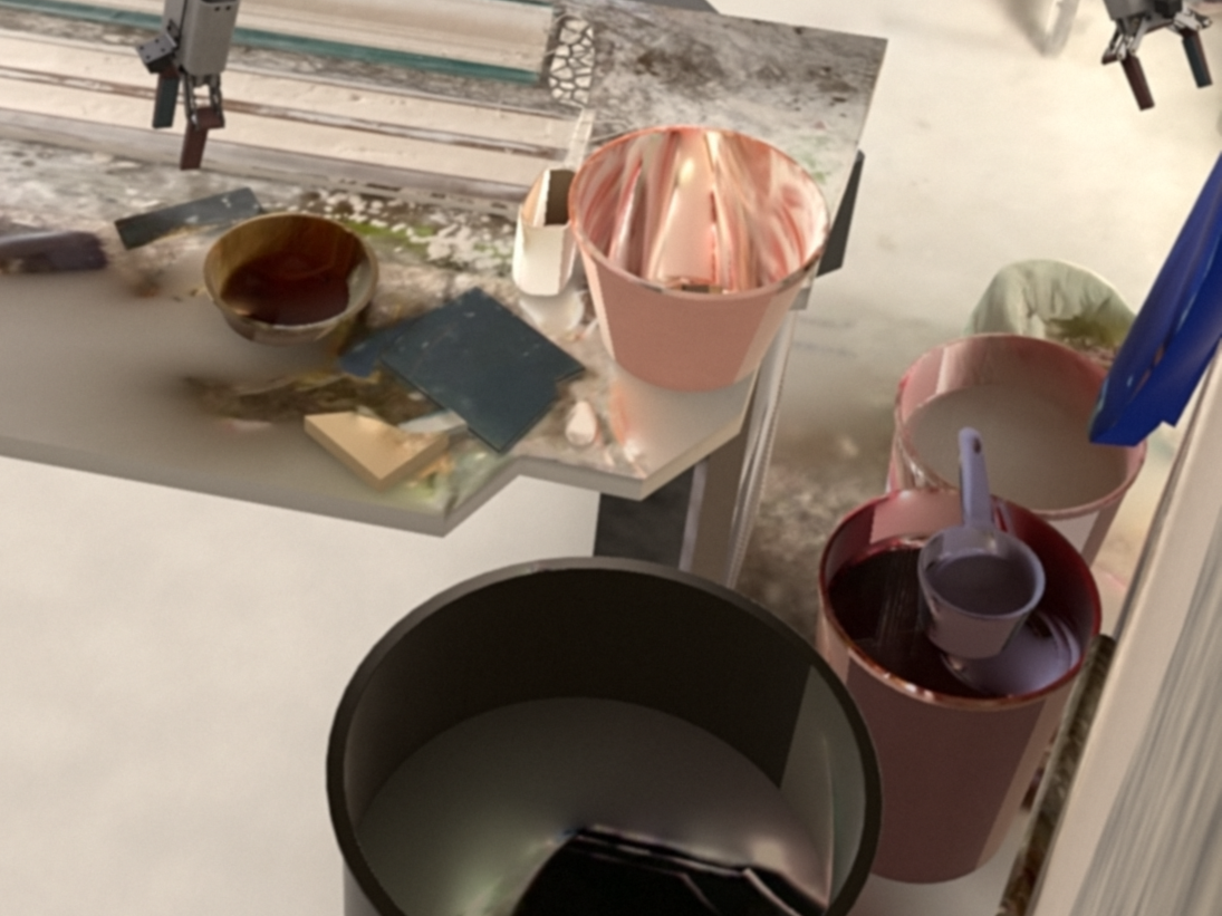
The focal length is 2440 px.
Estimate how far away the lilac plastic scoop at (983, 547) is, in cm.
261.9
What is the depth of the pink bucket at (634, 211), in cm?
246.8
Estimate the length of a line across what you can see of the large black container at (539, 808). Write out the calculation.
Actual size ~ 49.1 cm
Edges: (328, 808), (882, 808)
Size in the image = 882 - 328 = 554 px
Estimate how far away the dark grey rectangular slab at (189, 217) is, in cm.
259.4
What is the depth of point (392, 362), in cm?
241.2
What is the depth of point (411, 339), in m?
2.44
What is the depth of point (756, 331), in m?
2.35
